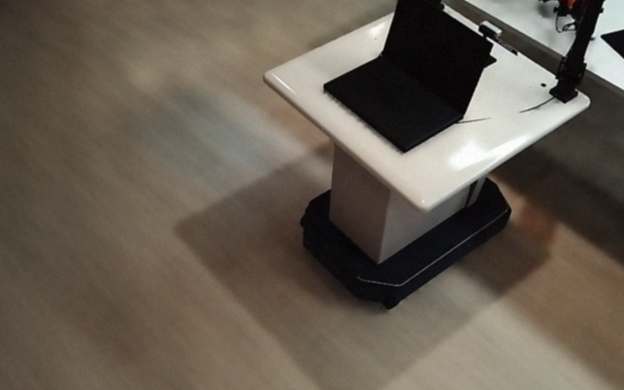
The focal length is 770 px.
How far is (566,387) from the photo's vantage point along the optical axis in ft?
8.502

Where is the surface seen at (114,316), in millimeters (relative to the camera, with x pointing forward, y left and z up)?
(2749, 705, -433)

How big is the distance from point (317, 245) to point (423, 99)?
73.0cm

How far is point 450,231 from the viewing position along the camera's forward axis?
9.454 ft

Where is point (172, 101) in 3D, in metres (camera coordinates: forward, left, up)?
(3.564, 0.642, 0.430)

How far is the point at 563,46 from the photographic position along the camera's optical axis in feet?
8.789

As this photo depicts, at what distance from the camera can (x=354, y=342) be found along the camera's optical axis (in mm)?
2697

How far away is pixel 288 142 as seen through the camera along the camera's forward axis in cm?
339.5

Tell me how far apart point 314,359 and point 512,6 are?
4.863 feet

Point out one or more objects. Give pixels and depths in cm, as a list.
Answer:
- laptop (425, 37): 240.7 cm

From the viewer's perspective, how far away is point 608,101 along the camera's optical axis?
3653mm

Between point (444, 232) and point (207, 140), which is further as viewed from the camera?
point (207, 140)

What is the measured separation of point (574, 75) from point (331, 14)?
6.241 ft

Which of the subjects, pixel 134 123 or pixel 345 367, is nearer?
pixel 345 367

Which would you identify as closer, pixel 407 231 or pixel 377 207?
pixel 377 207

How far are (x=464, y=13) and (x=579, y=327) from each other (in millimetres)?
2008

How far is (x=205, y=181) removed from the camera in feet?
10.554

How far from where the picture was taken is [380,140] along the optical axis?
231.3cm
